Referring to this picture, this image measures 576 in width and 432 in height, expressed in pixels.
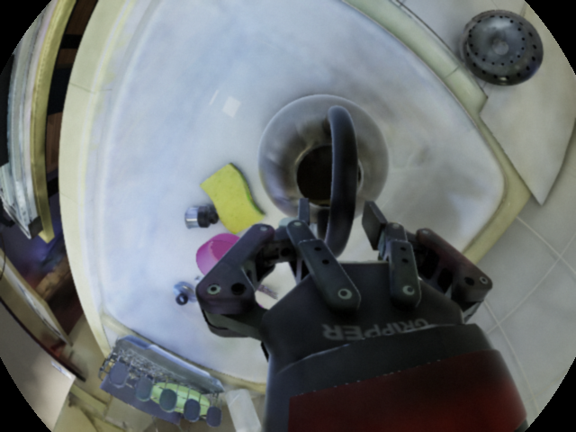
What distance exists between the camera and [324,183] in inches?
14.71

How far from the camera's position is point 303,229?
0.380ft

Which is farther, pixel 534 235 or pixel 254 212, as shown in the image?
pixel 254 212

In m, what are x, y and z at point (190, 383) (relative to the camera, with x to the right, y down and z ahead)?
(-0.299, 0.513, 0.492)

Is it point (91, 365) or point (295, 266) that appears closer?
point (295, 266)

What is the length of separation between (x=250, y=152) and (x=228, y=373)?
546 millimetres

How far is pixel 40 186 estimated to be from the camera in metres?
0.210

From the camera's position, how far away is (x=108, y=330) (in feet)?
1.348

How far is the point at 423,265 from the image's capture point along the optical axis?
0.394ft

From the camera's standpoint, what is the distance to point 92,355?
0.844m

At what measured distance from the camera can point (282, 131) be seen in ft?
0.775

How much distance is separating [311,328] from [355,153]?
0.369 ft

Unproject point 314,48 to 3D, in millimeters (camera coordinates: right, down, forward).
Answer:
(37, -237, 247)

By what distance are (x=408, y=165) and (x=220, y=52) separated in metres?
0.365

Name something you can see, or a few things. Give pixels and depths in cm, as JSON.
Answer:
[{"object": "metal strainer", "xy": [478, 64], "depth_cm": 11.2}, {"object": "yellow sponge", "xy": [226, 186], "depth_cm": 36.4}, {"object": "small cylinder", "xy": [193, 220], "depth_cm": 38.2}, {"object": "grey dish rack", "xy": [150, 358], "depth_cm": 41.1}]

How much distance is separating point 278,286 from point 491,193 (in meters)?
0.460

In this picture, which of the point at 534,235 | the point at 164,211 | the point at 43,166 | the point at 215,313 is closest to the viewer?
the point at 215,313

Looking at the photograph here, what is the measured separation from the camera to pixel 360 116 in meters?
0.228
